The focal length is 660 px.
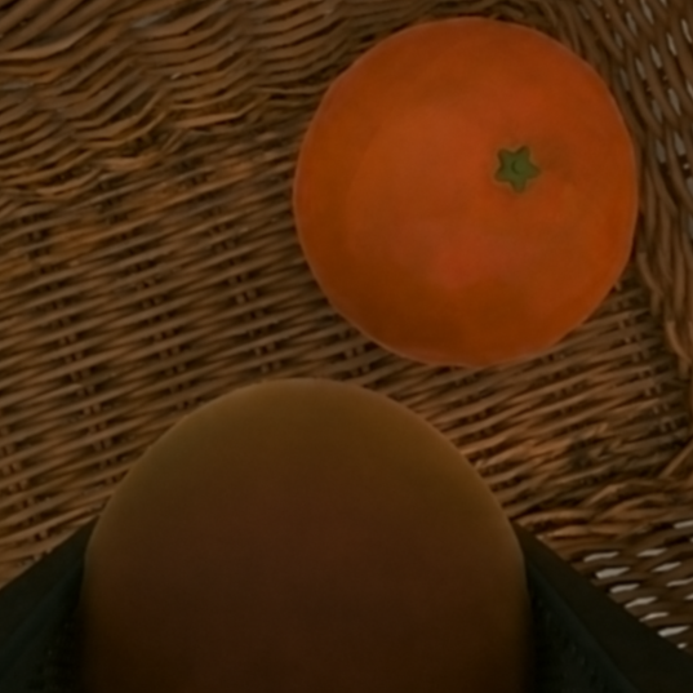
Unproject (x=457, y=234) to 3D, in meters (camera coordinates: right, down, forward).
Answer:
(0.019, -0.020, 0.117)

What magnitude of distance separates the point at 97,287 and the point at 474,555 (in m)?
0.133

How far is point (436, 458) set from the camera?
0.093m

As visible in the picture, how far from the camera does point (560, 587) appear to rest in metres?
0.092

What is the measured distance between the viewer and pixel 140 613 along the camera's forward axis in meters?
0.079

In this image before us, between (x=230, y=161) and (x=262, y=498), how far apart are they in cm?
12.2

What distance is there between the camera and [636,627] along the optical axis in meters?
0.084

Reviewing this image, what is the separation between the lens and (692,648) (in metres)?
0.150

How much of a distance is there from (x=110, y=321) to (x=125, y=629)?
11.4 cm

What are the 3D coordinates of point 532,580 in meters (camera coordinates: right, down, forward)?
(0.025, 0.031, 0.094)

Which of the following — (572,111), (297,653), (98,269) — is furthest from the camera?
(98,269)

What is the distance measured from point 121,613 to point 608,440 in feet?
0.475

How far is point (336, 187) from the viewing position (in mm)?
123

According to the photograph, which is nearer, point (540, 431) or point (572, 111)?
point (572, 111)

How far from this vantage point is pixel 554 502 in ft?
0.618

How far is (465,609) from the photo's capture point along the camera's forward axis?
0.081 m

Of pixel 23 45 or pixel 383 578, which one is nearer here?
pixel 383 578
